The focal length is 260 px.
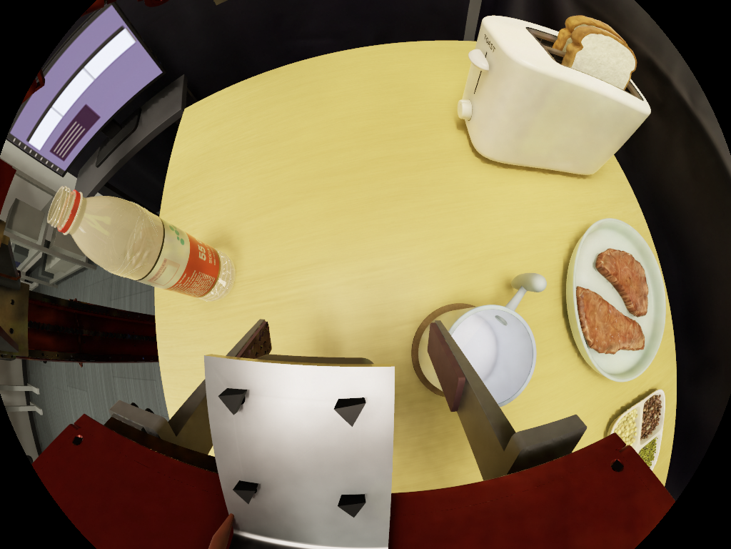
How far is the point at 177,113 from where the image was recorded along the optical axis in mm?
486

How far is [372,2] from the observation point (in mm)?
485

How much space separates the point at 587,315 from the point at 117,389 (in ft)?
6.89

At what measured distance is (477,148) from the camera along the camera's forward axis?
28.7cm

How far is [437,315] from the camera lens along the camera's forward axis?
262mm

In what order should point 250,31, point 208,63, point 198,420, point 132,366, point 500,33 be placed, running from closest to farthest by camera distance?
point 198,420
point 500,33
point 250,31
point 208,63
point 132,366

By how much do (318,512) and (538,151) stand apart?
35.9 cm

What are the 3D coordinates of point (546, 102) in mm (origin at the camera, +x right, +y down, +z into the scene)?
(176, -167, 176)

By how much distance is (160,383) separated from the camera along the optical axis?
1.02 metres

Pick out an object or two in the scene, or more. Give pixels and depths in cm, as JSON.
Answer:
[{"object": "clear plastic bottle", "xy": [203, 266], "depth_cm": 23.0}, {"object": "white toaster", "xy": [515, 56], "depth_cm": 15.0}, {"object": "white divided tray", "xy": [615, 423], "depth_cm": 18.9}, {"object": "brown steak", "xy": [600, 323], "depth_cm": 22.2}]

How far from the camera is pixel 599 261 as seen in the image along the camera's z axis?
0.24 meters

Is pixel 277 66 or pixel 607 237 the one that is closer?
pixel 607 237

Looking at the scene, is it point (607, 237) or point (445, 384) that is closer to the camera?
point (445, 384)

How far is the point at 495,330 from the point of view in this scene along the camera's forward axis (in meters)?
0.24

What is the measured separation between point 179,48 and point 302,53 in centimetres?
41.4

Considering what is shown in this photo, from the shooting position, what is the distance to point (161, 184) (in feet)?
3.46

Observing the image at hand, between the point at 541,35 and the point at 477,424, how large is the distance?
0.37 m

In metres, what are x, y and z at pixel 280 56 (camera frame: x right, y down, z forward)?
(-0.278, -0.717, 0.632)
